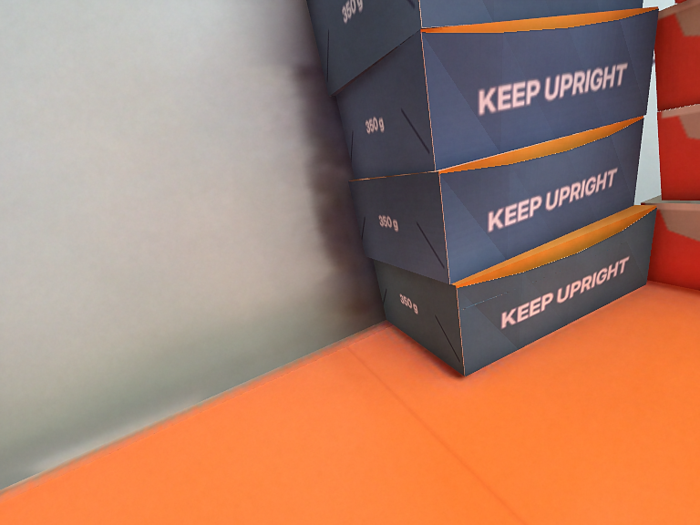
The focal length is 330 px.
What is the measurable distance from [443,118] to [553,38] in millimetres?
73

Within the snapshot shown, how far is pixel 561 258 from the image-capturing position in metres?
0.197

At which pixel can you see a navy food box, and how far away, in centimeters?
[550, 91], 17.8 centimeters

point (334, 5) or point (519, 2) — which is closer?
point (519, 2)

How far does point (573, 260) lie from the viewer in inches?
7.94

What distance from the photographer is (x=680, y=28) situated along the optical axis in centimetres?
20.5

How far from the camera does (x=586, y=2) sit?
182 millimetres

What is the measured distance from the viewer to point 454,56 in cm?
15.2

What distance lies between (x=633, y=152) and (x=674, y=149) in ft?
0.091

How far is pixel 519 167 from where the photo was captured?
0.577 feet

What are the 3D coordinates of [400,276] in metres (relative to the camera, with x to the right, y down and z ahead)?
(0.036, 0.010, 0.235)

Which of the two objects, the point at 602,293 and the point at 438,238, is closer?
the point at 438,238

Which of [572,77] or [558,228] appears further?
[558,228]

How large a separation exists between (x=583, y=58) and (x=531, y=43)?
0.133ft

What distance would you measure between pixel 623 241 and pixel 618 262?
0.049ft

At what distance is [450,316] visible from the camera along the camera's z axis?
19.1cm

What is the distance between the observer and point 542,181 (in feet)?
0.614

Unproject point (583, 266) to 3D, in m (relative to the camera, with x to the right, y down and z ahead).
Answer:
(0.146, 0.003, 0.208)
